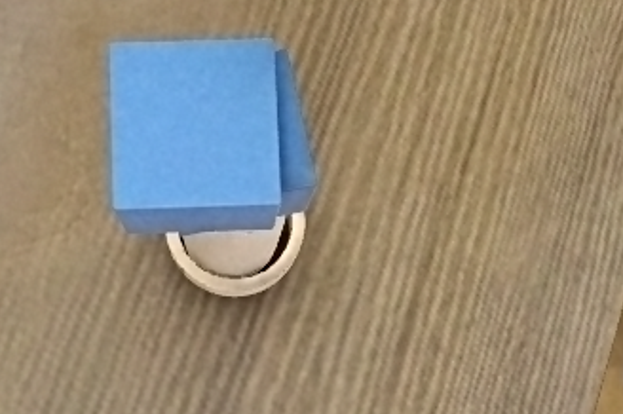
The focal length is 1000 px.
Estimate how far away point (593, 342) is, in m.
0.318
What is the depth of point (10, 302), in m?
0.316
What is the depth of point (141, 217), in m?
0.182
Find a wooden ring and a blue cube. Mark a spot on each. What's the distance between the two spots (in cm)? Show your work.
Wooden ring: at (295, 228), depth ~ 30.5 cm
Blue cube: at (215, 114), depth ~ 17.7 cm
Offset across the image ~ 2.5 cm
Depth offset = 30.5 - 17.7 = 12.8 cm
Straight-line distance = sqrt(offset across the image**2 + depth offset**2) = sqrt(2.5**2 + 12.8**2) = 13.0 cm
